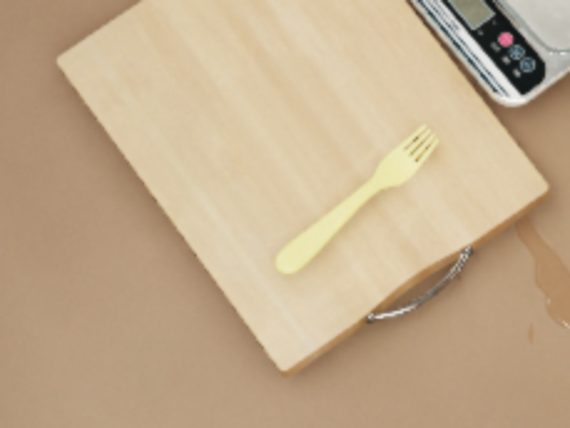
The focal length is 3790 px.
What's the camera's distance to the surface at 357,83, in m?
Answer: roughly 3.02 metres
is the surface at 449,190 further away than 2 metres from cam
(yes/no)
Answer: yes
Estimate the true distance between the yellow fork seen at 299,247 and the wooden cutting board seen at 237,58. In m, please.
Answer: roughly 0.17 metres
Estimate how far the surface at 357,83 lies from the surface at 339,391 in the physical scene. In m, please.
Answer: roughly 0.25 metres
